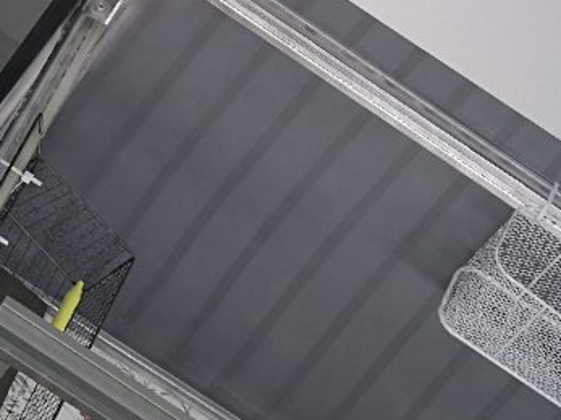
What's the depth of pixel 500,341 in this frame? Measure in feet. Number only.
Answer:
15.5
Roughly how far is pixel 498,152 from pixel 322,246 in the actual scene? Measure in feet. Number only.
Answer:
0.8
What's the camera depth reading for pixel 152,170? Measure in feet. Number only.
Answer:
15.9
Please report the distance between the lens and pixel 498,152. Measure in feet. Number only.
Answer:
15.4
